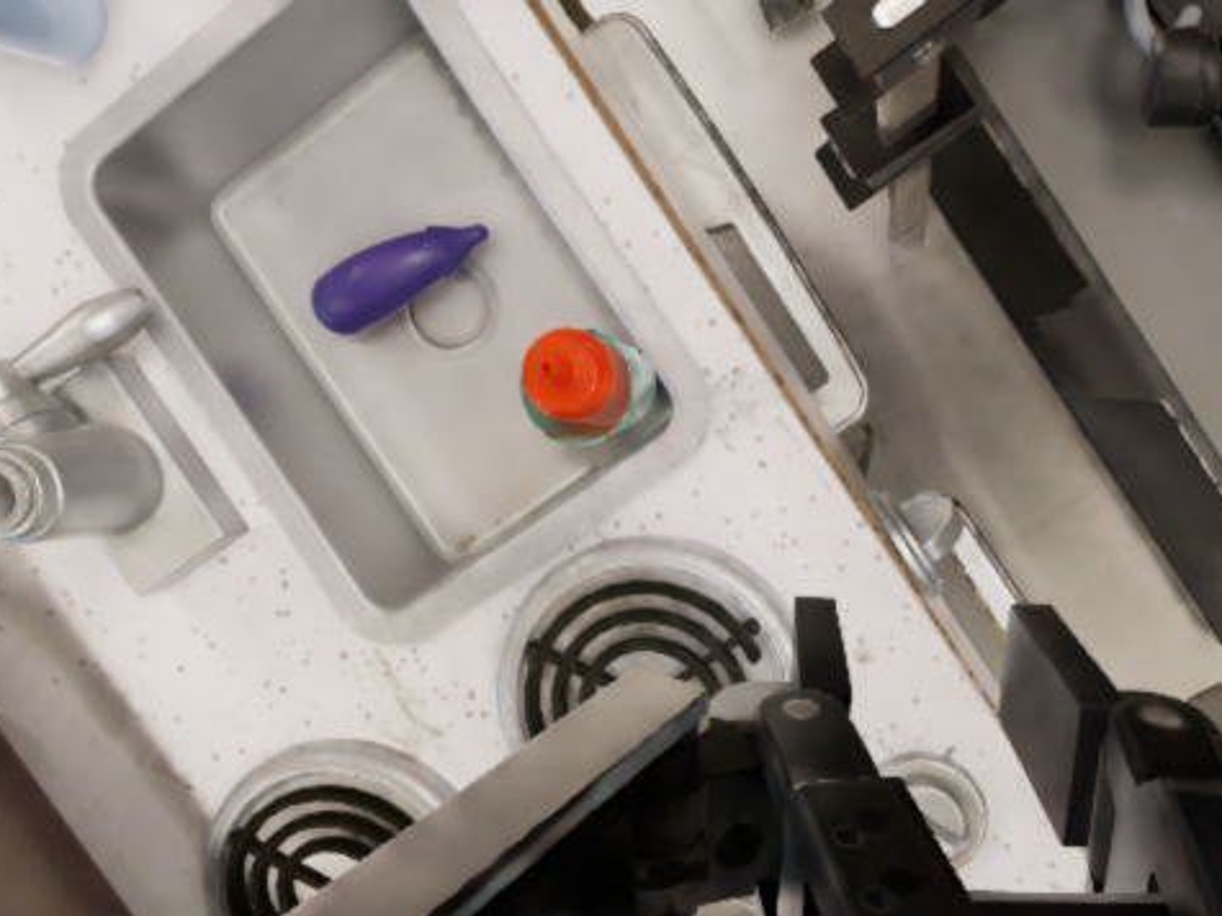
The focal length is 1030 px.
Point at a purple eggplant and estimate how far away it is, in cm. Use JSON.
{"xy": [374, 281], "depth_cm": 46.2}
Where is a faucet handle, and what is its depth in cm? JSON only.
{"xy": [73, 338], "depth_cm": 40.0}
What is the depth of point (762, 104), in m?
0.934
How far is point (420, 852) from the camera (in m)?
0.088
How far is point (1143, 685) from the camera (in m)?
0.966
